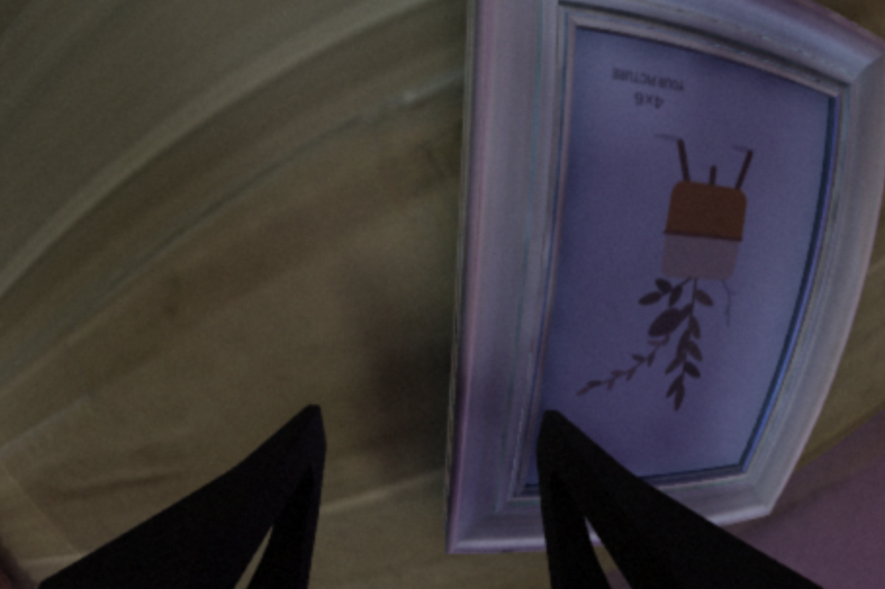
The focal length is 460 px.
For alignment with the surface at (603,166), is a left correction of the hand required? Answer yes or no.
=> no
For alignment with the surface at (228,420), is a left correction of the hand required? Answer yes or no.
=> yes
For alignment with the surface at (135,4), is a left correction of the hand required? Answer yes or no.
=> yes
How far forward of the tool tip is the surface at (603,166), along the tool axis? In inches, please. Just the number.
=> 1.4
How far must the jaws travel forward to reach the level of the surface at (135,4)? In inches, please. Just the number.
=> 2.1
up or down, end-effector frame, gripper line to the surface at (603,166), how far
In inches, please.
=> 2.2 up
